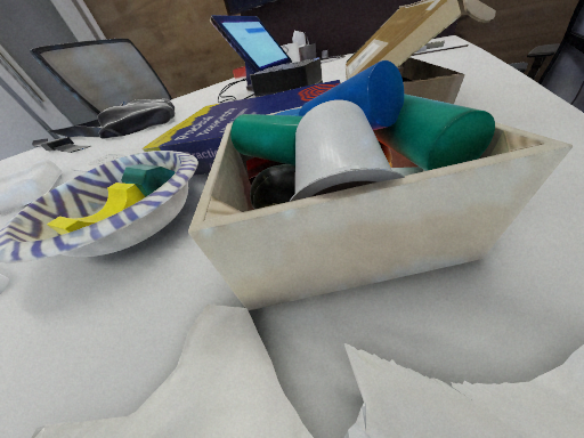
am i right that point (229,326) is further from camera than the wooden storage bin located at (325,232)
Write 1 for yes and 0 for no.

1

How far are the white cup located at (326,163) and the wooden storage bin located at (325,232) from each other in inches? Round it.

My estimate is 1 in.

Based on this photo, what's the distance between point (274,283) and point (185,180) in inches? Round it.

They're about 5 in apart.

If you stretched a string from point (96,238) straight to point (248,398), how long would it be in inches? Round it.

Around 5 in.

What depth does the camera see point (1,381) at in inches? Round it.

That's 4 in.

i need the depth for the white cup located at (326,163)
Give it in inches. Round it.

The white cup located at (326,163) sits about 3 in away.

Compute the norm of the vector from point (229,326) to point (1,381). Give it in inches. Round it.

Roughly 5 in.

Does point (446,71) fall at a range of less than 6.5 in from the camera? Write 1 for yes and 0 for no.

0

